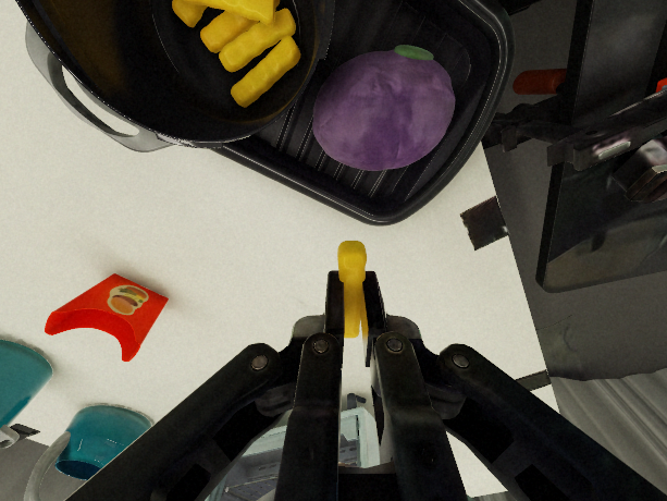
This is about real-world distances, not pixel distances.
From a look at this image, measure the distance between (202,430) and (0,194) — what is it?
33.6cm

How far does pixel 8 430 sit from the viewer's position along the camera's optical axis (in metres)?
0.32

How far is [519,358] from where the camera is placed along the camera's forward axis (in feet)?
1.19

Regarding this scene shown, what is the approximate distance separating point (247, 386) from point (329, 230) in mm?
193

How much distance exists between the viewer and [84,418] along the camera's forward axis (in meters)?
0.41

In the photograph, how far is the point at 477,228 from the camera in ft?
0.82

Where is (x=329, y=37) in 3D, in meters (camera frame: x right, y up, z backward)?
(-0.001, 0.089, -0.108)

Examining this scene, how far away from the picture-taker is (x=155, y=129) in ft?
0.40

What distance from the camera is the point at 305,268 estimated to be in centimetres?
27.7

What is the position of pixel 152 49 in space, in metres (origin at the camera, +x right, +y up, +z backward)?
(-0.113, 0.126, -0.164)

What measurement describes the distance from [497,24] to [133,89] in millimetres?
204

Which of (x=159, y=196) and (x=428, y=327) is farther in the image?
(x=428, y=327)

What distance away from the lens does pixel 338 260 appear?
0.10 metres

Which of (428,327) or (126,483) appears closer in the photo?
(126,483)

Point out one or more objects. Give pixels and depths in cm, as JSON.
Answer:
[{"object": "purple vegetable", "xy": [395, 95], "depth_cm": 13.6}, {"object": "yellow fry", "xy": [255, 43], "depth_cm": 16.1}, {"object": "red container", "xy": [114, 307], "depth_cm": 25.4}]

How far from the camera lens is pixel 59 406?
1.448 ft

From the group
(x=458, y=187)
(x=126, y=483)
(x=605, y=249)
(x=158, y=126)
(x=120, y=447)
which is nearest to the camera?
(x=126, y=483)

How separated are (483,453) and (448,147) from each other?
7.12 inches
